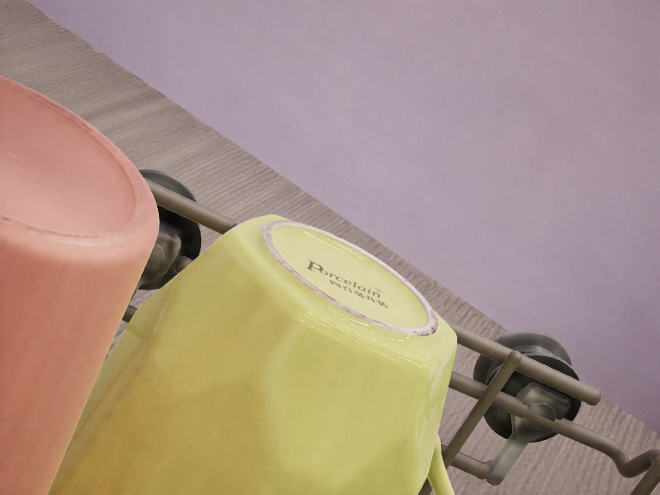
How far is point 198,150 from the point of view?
766mm

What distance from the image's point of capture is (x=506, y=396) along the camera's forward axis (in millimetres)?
486

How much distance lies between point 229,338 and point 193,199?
111mm

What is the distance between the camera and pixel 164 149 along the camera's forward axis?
2.447 ft

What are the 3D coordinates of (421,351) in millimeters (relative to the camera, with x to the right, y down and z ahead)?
(20, 23, 379)

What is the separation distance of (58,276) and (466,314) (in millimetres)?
479

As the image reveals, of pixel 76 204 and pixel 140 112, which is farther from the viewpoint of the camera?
pixel 140 112

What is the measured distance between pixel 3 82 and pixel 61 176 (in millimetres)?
29

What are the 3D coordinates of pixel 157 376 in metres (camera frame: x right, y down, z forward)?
(-0.038, 0.028, 0.376)

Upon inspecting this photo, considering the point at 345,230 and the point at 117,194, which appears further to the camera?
the point at 345,230

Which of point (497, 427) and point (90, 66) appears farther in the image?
point (90, 66)

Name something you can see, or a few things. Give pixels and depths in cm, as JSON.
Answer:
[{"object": "grey wire dish rack", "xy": [522, 392], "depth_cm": 48.9}]

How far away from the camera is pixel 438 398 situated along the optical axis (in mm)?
392

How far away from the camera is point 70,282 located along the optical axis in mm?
301

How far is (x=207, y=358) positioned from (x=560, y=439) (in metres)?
0.354

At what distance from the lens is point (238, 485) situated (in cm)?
36.8

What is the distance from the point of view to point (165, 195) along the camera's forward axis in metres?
0.449

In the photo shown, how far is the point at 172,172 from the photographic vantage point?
2.391 feet
